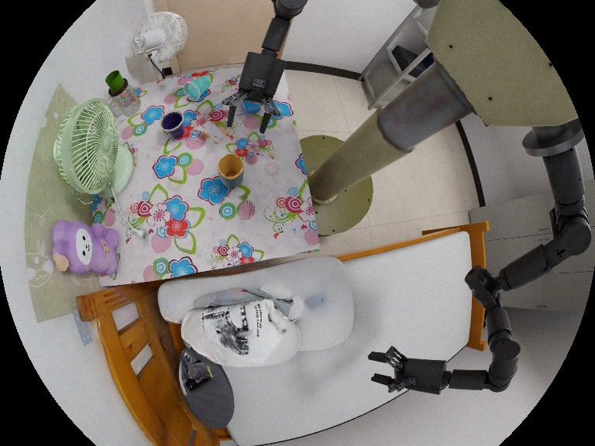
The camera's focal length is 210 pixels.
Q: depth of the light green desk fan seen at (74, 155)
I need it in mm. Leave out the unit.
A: 224
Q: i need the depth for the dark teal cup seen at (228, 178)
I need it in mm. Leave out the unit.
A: 474
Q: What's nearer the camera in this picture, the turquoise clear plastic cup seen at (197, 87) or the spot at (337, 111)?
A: turquoise clear plastic cup seen at (197, 87)
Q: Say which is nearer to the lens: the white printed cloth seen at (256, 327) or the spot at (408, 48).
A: white printed cloth seen at (256, 327)
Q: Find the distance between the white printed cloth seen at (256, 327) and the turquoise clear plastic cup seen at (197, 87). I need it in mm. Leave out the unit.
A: 831
